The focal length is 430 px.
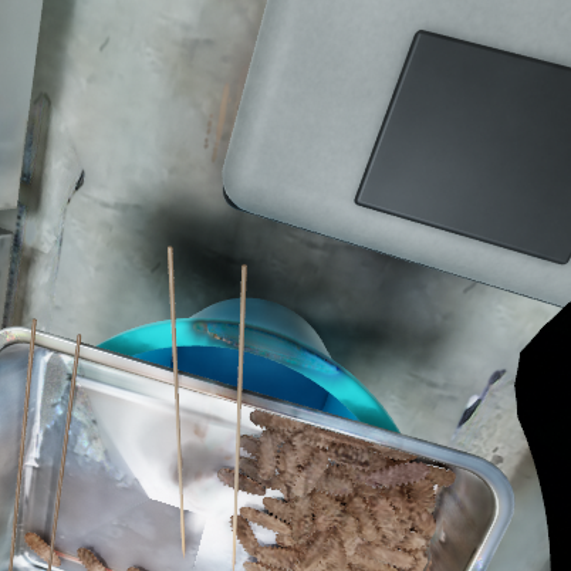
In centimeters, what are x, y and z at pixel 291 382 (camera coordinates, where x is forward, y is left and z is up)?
(67.7, -0.6, -15.5)

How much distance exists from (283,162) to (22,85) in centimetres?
33.1

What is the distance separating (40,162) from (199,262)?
28.8 cm

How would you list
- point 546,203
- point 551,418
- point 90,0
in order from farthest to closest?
point 90,0 → point 546,203 → point 551,418

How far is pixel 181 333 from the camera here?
33.5 centimetres

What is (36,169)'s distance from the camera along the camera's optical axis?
0.628m

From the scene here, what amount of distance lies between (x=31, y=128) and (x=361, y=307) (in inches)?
22.11

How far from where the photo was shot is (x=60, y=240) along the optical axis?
2.126 feet

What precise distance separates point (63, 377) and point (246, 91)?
319 millimetres

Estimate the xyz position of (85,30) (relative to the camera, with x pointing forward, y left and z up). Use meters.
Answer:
(0.592, 0.281, 0.354)

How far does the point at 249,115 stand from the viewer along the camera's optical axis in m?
0.427

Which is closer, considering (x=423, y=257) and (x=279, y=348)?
(x=279, y=348)

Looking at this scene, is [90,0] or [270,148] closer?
[270,148]

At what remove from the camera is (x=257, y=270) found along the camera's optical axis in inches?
25.62

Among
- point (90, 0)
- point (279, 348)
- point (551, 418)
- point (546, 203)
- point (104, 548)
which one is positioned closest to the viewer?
point (551, 418)

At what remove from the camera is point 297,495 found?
339 mm

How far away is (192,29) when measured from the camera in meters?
0.591

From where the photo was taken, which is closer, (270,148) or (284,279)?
(270,148)

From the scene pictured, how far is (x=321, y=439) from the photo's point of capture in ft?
1.080

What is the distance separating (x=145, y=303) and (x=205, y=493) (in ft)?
1.236

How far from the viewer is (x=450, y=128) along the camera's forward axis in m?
0.414

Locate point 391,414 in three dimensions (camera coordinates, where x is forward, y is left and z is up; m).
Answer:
(0.689, -0.159, -0.202)

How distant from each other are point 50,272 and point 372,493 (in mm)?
583
